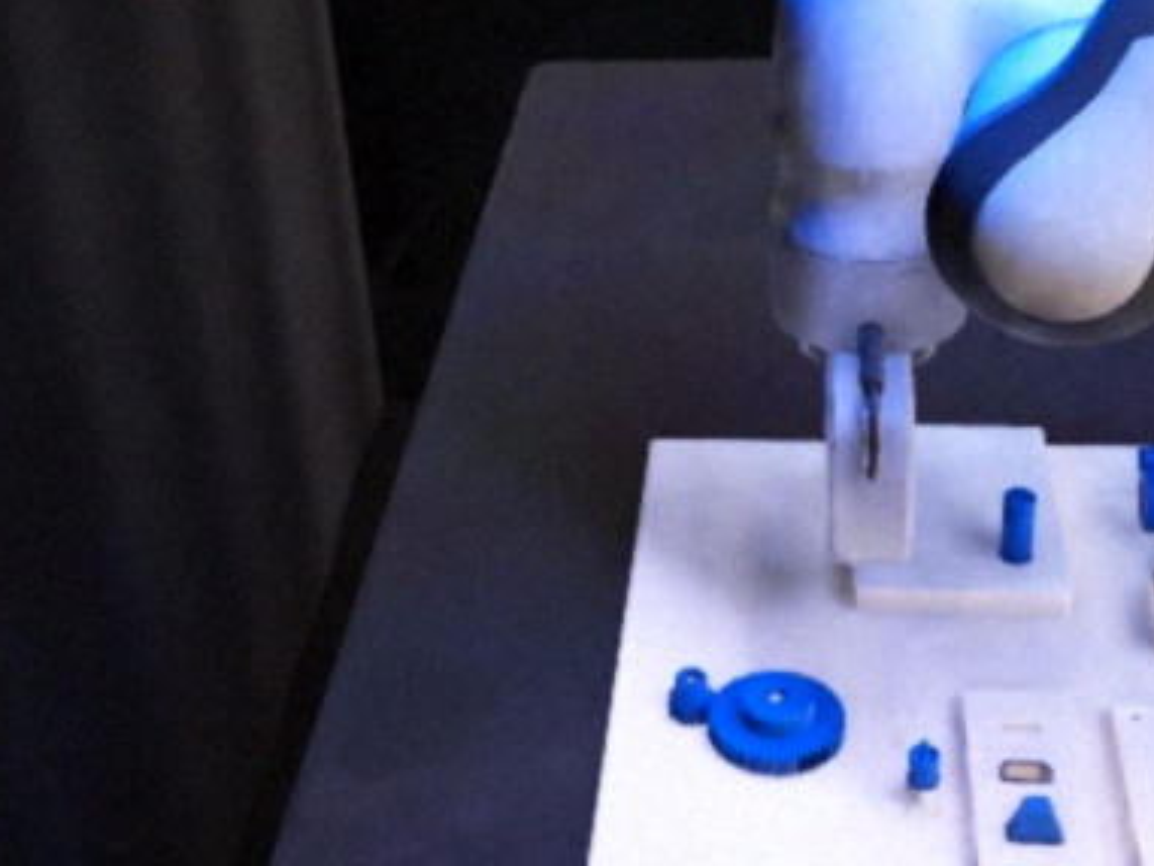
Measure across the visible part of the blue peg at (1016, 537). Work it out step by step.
True span ≈ 4.0 cm
Edge pixels: (1014, 565), (1020, 487)
Apparent span = √((1020 − 1014)² + (565 − 487)²) = 78 px
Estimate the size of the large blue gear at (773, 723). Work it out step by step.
True span ≈ 6.0 cm
Edge pixels: (709, 723), (844, 723)
Apparent span = 844 − 709 = 135 px
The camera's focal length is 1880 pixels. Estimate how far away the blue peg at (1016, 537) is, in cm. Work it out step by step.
Distance from the camera = focal length × true span / apparent span = 1880 × 4.0 / 78 = 96.4 cm
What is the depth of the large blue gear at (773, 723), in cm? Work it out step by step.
Distance from the camera = focal length × true span / apparent span = 1880 × 6.0 / 135 = 83.6 cm
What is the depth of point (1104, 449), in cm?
103.9
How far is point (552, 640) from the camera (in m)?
0.929
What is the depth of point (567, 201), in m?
1.366
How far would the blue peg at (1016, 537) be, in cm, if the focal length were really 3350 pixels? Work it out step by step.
Distance from the camera = focal length × true span / apparent span = 3350 × 4.0 / 78 = 171.8 cm
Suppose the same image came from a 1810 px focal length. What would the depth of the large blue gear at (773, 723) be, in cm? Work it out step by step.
Distance from the camera = focal length × true span / apparent span = 1810 × 6.0 / 135 = 80.4 cm
